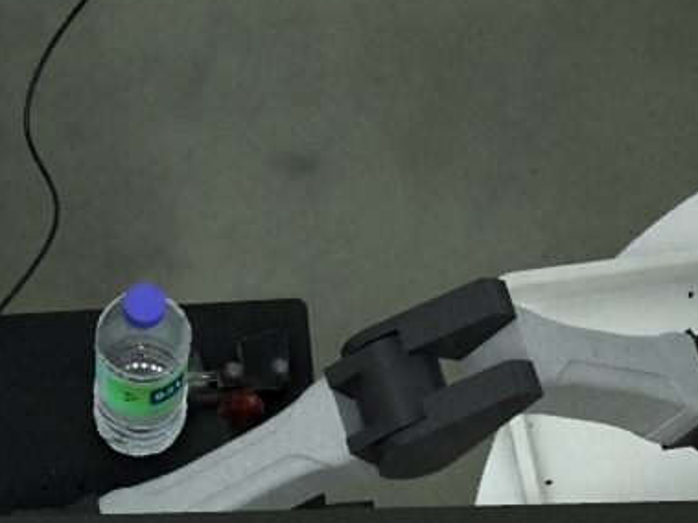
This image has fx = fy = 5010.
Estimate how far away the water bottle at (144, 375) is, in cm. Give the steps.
Physical size ≈ 6.4 cm
Edge pixels: (95, 373), (185, 378)
Size in pixels = √((185 − 95)² + (378 − 373)²) = 90 px
Depth = focal length × physical size ÷ size in pixels = 5010 × 6.4 ÷ 90 = 356.3 cm
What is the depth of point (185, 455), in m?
3.669
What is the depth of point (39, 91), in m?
4.751
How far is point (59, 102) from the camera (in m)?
4.745
